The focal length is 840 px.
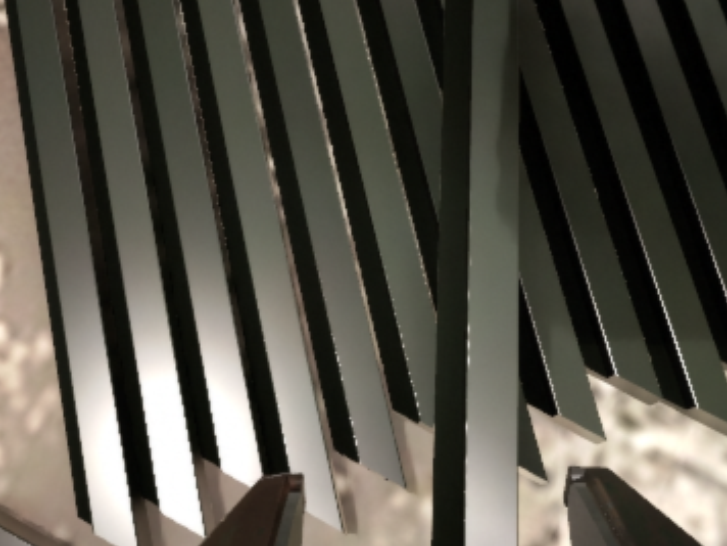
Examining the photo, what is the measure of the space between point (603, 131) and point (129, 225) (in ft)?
0.342

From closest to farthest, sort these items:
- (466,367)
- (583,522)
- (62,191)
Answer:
(583,522) < (466,367) < (62,191)

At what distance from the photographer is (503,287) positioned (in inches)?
5.16

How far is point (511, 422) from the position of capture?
0.126 m

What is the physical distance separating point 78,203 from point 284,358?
5.6 centimetres

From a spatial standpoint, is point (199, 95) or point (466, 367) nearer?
point (466, 367)

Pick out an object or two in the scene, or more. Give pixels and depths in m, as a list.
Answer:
- dark moulding strip (480,536): 0.123 m

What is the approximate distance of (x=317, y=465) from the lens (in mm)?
165

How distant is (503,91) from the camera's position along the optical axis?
0.455 ft

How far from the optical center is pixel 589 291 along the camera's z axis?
173mm

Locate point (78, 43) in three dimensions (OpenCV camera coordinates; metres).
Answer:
(-0.066, -0.053, 0.199)

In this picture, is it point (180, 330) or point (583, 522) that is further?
point (180, 330)

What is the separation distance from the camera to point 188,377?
0.177 meters

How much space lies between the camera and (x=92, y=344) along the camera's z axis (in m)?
0.173

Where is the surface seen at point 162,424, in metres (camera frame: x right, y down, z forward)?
(-0.040, 0.030, 0.168)

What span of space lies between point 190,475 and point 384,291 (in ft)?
0.177

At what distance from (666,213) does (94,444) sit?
12.6cm

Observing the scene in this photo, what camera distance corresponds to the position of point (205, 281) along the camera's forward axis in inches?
6.94
